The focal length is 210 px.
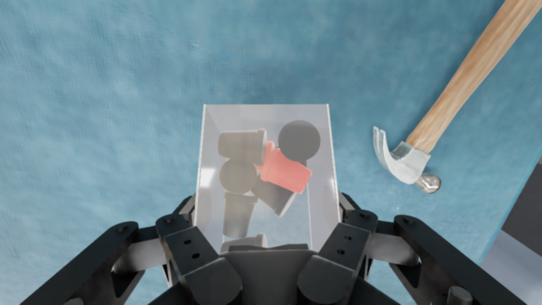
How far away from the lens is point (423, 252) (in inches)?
3.12

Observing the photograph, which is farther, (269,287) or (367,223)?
(367,223)

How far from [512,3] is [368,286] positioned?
0.259 metres

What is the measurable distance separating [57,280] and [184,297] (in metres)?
0.042

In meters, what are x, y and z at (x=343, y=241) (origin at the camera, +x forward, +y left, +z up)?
(0.076, -0.026, -0.032)

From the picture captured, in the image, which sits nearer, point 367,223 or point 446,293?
point 446,293

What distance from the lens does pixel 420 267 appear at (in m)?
0.096

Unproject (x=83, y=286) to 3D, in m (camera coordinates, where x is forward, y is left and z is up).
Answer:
(0.066, 0.058, -0.041)

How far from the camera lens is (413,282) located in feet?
0.289

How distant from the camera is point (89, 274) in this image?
69mm

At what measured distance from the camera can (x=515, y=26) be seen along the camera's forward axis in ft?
0.578

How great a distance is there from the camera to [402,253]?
9.6 centimetres

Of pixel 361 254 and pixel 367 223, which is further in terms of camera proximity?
pixel 367 223

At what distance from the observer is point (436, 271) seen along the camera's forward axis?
73mm

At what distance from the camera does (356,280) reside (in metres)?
0.066

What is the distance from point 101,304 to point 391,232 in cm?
11.7
